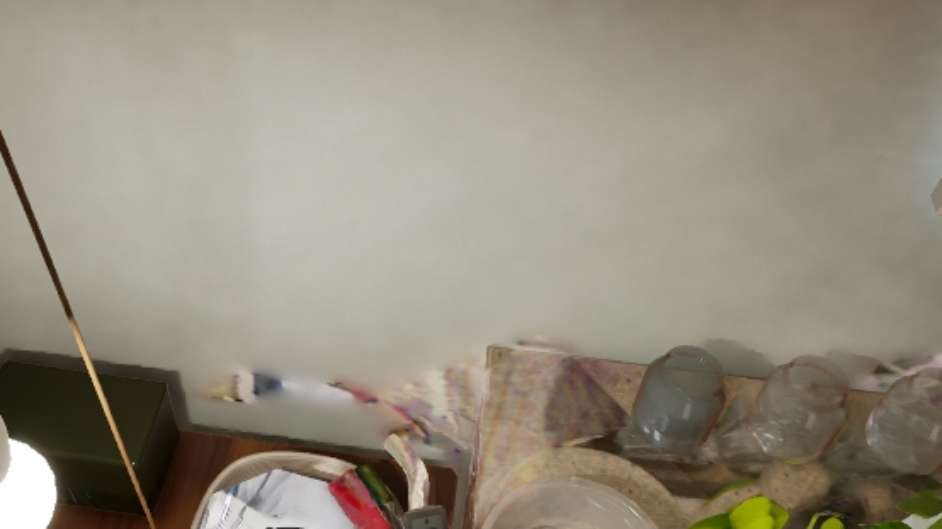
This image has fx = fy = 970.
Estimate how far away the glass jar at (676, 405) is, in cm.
125.7
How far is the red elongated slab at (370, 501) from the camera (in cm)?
127.3
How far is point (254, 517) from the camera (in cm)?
125.9
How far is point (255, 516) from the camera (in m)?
1.261
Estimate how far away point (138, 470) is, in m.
1.262
